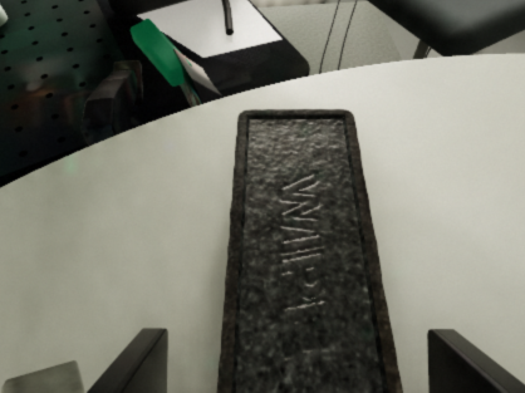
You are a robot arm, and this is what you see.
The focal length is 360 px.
Operator: Does pixel column 206, row 330 lie left or right of the jaws?
Robot: left
Operator: Compute the distance from the fingertips to the dark grey eraser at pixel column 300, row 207. I need it in mm. Number only.
Robot: 45
